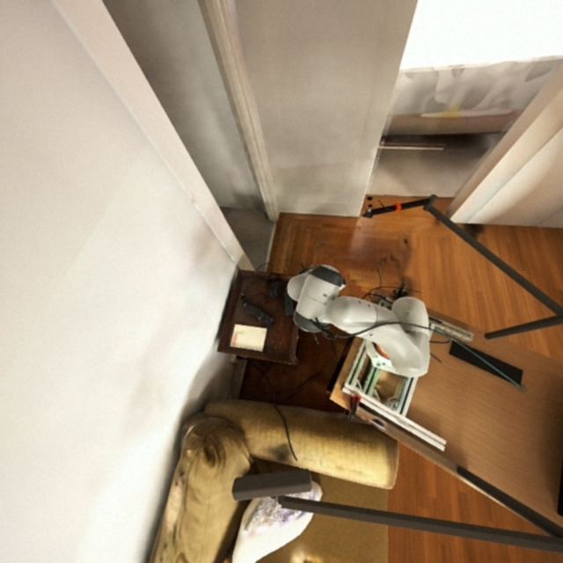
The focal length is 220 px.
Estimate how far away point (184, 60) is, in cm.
131.6
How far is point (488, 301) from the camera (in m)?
1.73
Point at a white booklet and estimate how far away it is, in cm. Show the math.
Pixel: (240, 332)
Edges: (233, 334), (264, 340)
Size in pixels = √((264 - 233)² + (340 - 334)²) = 32 px
Physical size ≈ 18.4 cm
Depth = focal length · physical size / size in pixels = 220 · 18.4 / 32 = 126.5 cm
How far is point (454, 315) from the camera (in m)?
1.73
